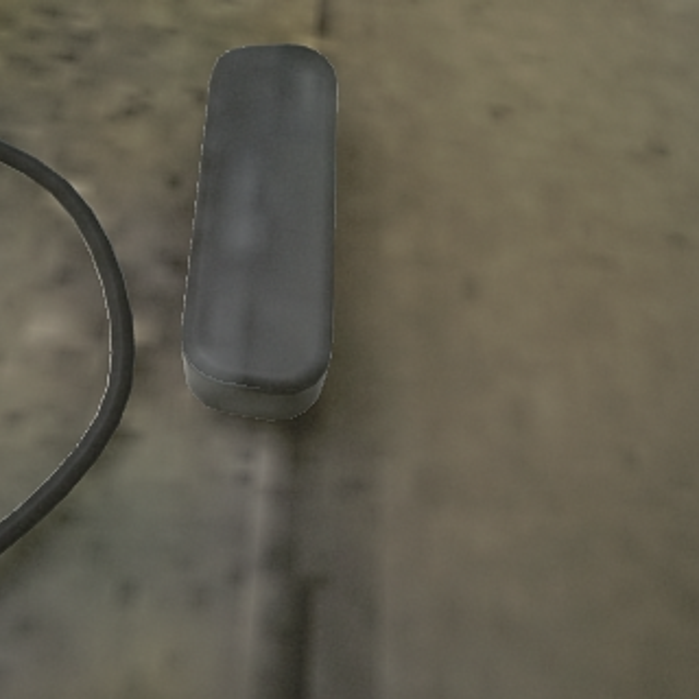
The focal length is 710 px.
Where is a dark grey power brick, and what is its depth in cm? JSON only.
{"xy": [245, 191], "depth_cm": 17.9}
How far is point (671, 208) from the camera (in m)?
0.237
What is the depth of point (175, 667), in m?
0.156
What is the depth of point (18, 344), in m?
0.179
